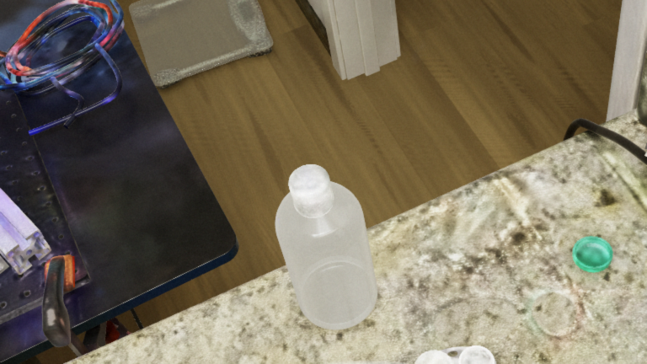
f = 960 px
closest to cam between the spot at pixel <631, 325> and the spot at pixel <138, 264>?
the spot at pixel <631, 325>

Can you tell how far the spot at pixel <401, 147> is from the camera?
198.4 centimetres

What's the range from the camera to the clear bottle near <346, 299>?
74.5 centimetres

Okay, the spot at pixel <199, 75> versus the spot at pixel <612, 311>: which one's closer to the camera?
the spot at pixel <612, 311>

Which has the larger distance to the camera, the black power cord near <627, 142> or the spot at pixel <95, 249>?
the spot at pixel <95, 249>

Quick one: depth of the green bottle cap near <585, 255>?
79.0 centimetres

